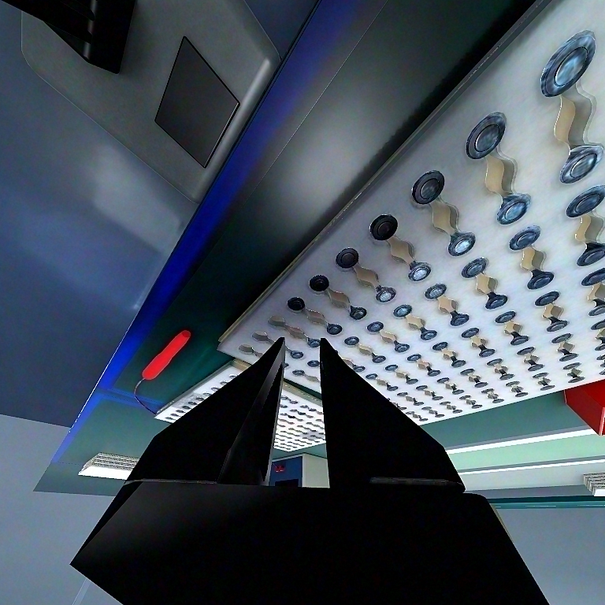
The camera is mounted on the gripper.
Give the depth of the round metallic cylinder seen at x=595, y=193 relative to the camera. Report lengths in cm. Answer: It's about 8.0 centimetres away.
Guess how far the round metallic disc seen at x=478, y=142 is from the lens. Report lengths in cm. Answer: Roughly 7.0 centimetres.
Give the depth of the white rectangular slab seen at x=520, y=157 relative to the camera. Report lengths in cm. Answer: Around 7.4 centimetres.
